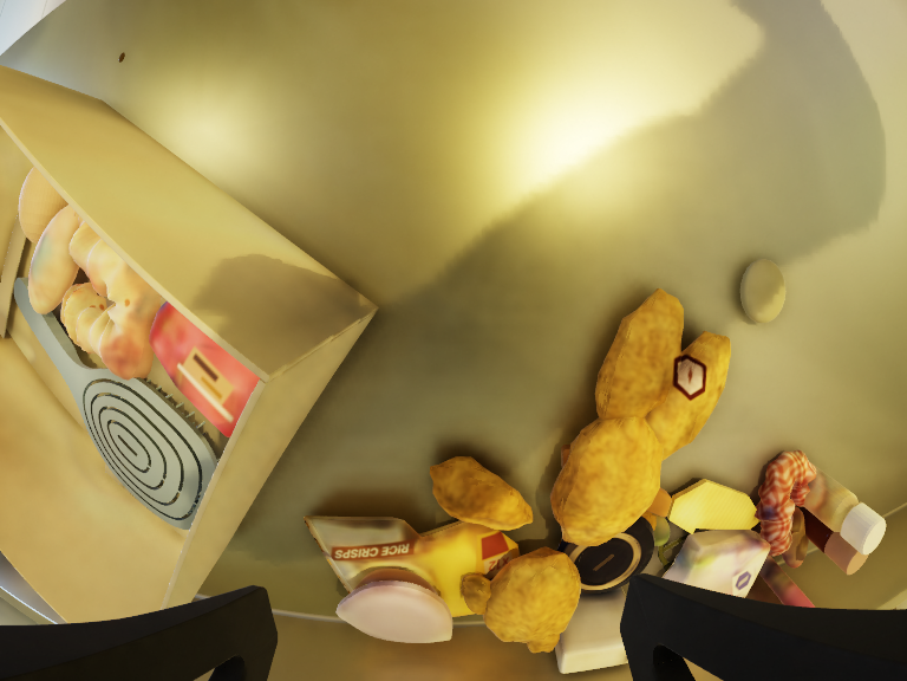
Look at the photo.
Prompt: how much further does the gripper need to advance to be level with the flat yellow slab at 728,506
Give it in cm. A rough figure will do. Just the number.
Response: 17

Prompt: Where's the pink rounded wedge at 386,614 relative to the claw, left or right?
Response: left

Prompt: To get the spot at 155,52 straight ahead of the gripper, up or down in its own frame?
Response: up

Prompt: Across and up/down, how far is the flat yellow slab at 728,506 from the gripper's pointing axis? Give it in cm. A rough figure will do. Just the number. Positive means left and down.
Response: (-19, 7)

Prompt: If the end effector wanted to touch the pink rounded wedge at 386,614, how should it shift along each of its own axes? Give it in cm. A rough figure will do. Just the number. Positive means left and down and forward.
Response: (4, 12, 15)

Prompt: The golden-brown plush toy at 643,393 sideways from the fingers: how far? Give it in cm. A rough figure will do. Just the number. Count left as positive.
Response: -10

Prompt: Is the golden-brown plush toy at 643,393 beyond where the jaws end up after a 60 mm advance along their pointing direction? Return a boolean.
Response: true

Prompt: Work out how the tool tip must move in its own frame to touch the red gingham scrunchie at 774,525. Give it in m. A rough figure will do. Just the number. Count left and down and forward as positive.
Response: (-0.24, 0.09, 0.15)

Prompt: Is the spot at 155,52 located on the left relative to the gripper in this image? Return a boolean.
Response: true

